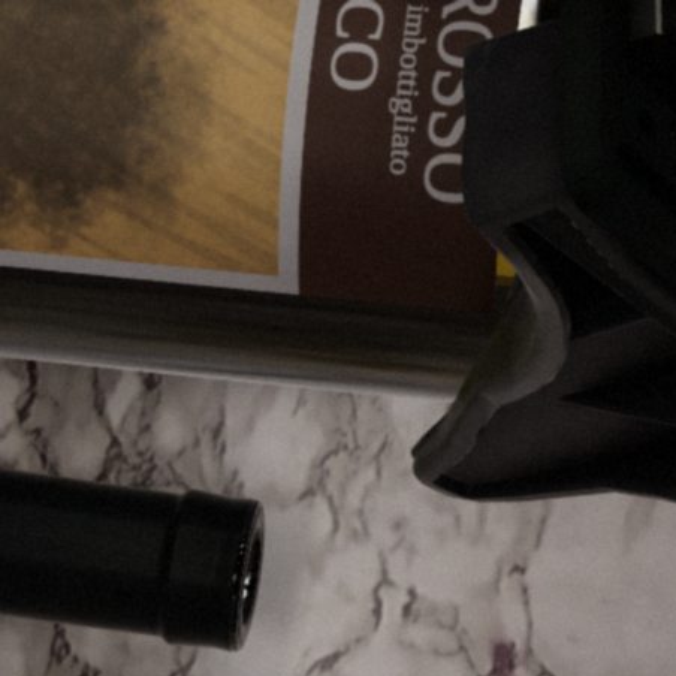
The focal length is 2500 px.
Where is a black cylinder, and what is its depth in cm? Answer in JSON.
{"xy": [106, 530], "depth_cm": 46.6}
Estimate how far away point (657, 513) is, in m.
0.536
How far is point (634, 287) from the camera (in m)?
0.267
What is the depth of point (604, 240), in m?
0.258
